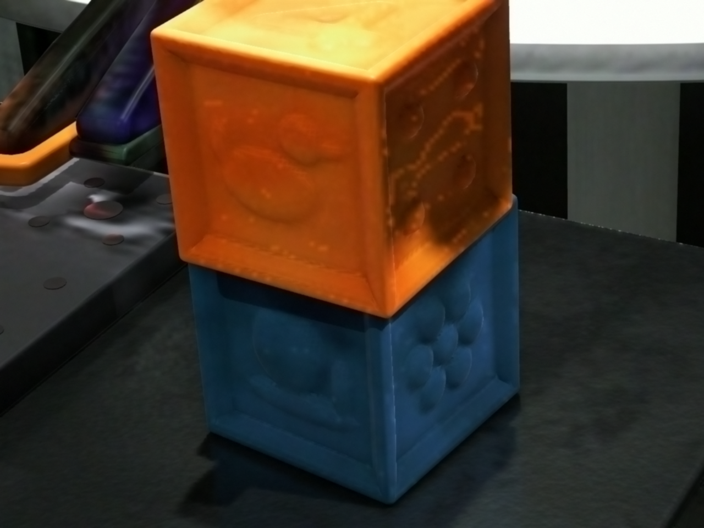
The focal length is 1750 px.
### Give me the range from the camera to the spot at x=311, y=440. Tell me briefly.
39.6 cm or so.

### Could you check if the spot at x=250, y=389 is closer to the camera than 20 cm? Return a boolean.
False

### The spot at x=92, y=429 or the spot at x=196, y=133, farther from camera? Tell me briefly.
I think the spot at x=92, y=429.

